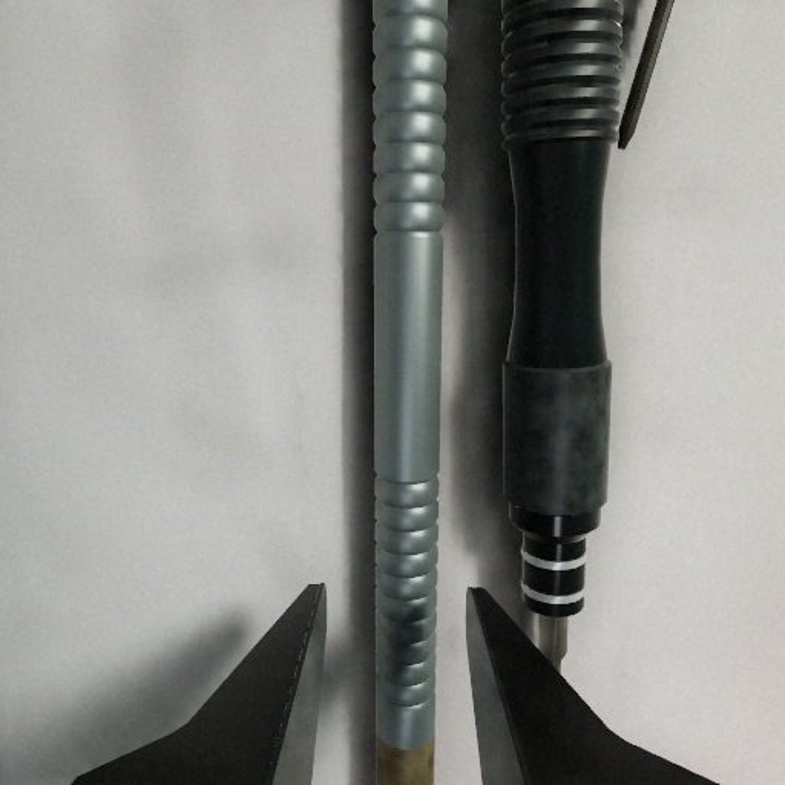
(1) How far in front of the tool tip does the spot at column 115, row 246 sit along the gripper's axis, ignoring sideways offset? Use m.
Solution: 0.015m
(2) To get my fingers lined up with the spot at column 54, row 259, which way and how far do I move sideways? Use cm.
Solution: Left 4.2cm
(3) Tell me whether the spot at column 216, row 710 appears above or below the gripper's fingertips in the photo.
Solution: Below
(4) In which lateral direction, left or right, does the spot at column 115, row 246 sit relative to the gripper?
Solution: Left
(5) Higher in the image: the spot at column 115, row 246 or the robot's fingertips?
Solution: The spot at column 115, row 246
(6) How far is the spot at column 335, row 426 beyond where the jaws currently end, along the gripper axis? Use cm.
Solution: 1.4cm
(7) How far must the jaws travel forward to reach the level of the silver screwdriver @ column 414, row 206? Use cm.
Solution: 0.8cm
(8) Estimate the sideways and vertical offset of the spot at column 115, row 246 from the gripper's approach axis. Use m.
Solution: Left 0.035m / up 0.040m
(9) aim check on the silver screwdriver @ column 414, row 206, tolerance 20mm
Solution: No
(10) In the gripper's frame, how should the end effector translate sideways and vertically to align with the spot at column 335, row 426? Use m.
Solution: Left 0.008m / up 0.017m
